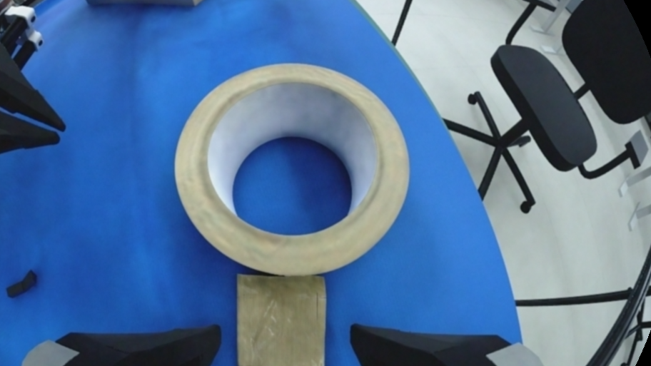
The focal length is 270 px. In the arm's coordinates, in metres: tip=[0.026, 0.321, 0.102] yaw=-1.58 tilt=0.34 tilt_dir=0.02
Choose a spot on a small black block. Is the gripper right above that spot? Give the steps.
Small black block: at (16, 290)
Where the gripper would land: (286, 329)
Offset right in the picture ≈ -0.232 m
Offset up in the picture ≈ -0.006 m (measured in the arm's xy plane; from this camera angle, the point appears above the landing spot)
Picture right, in the arm's axes = (cos(yaw), sin(yaw)) = (cos(-1.58), sin(-1.58)) = (-0.009, -1.000)
Picture up, in the arm's axes = (-sin(yaw), cos(yaw)) = (1.000, -0.009)
Move = offset right · picture right + offset up · picture up = -0.232 · (-0.009, -1.000) + (-0.006) · (1.000, -0.009) = (-0.004, 0.232) m
Target = tip + move = (0.026, 0.321) + (-0.004, 0.232) = (0.022, 0.553) m
Length of the move = √((-0.004)² + 0.232²) = 0.232 m
Lined up (within 0.02 m)? 0.232 ≥ 0.02, so no
